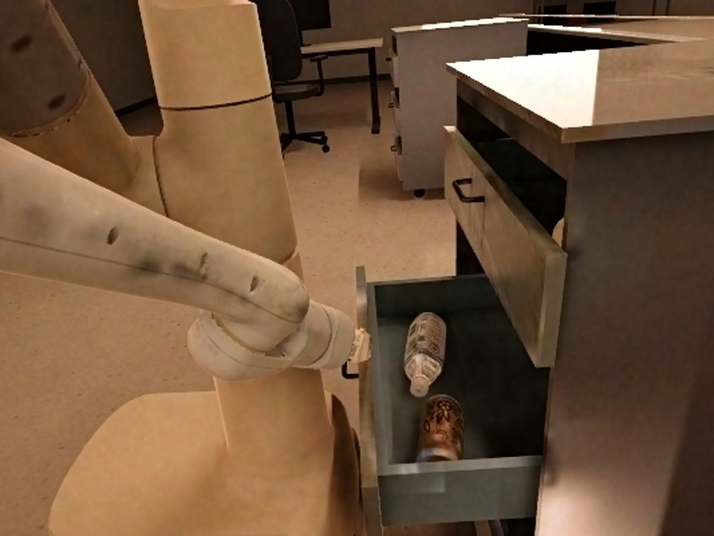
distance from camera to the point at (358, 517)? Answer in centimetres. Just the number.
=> 93.2
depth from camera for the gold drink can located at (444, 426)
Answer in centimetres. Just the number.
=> 73.6
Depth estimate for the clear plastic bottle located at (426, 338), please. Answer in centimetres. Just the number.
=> 92.6
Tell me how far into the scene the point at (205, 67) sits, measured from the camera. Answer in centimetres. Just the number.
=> 59.3
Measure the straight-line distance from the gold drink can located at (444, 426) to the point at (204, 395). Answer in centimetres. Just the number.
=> 55.7
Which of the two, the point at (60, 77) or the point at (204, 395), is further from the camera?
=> point at (204, 395)
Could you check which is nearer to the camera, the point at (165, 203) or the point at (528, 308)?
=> point at (528, 308)
